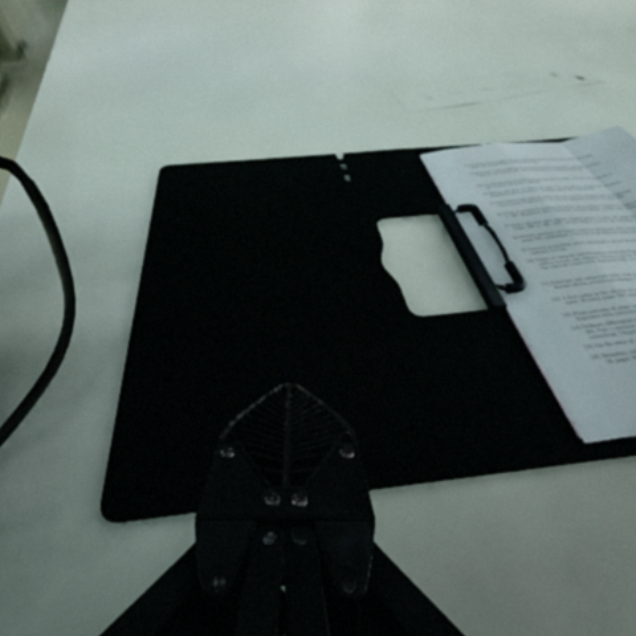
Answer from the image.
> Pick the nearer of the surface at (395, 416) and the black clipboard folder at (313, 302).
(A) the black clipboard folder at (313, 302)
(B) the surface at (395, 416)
B
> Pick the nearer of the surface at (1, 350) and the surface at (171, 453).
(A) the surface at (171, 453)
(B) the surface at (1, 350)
A
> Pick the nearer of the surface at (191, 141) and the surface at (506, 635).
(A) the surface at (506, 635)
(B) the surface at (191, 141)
A
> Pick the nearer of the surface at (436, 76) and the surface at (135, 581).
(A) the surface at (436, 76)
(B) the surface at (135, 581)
B
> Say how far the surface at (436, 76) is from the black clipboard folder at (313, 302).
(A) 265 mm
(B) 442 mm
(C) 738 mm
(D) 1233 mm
B
